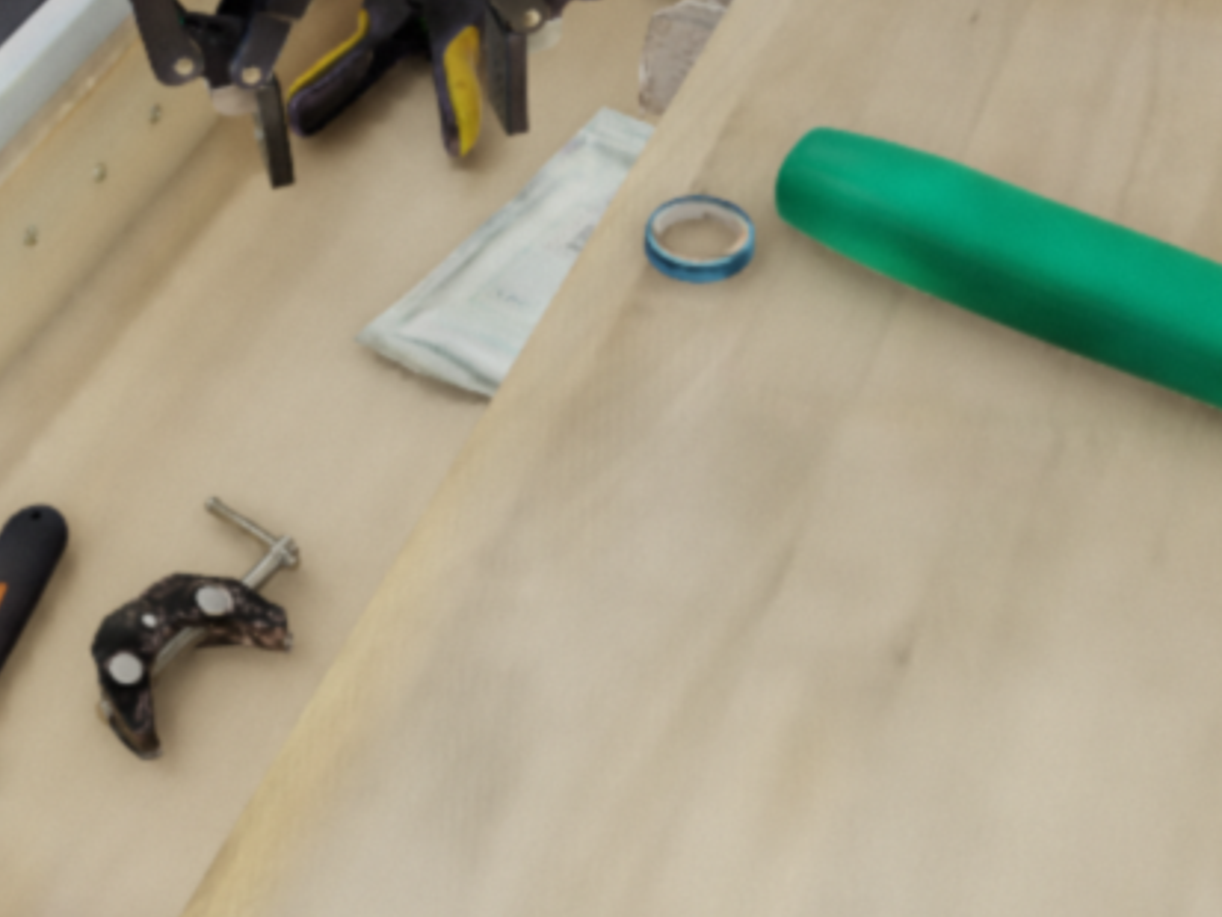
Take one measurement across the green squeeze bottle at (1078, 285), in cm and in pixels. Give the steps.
Physical span ≈ 4.4 cm
Opposite edges: (1056, 345), (1104, 219)
Apparent span = sqrt((1104 - 1056)^2 + (345 - 219)^2) = 135 px
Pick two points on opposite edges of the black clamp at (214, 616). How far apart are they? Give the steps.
Physical span ≈ 9.6 cm
Opposite edges: (112, 733), (285, 535)
Apparent span = sqrt((285 - 112)^2 + (733 - 535)^2) = 263 px
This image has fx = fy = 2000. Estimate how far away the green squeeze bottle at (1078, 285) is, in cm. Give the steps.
Depth = focal length * physical span / apparent span = 2000 * 4.4 / 135 = 65.2 cm
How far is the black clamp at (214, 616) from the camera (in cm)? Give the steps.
Depth = focal length * physical span / apparent span = 2000 * 9.6 / 263 = 73.0 cm
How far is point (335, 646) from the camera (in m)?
0.749
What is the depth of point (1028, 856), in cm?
51.8
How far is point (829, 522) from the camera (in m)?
0.595
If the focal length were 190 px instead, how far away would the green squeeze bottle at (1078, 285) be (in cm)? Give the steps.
Depth = focal length * physical span / apparent span = 190 * 4.4 / 135 = 6.2 cm
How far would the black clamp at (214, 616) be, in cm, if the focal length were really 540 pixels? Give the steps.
Depth = focal length * physical span / apparent span = 540 * 9.6 / 263 = 19.7 cm
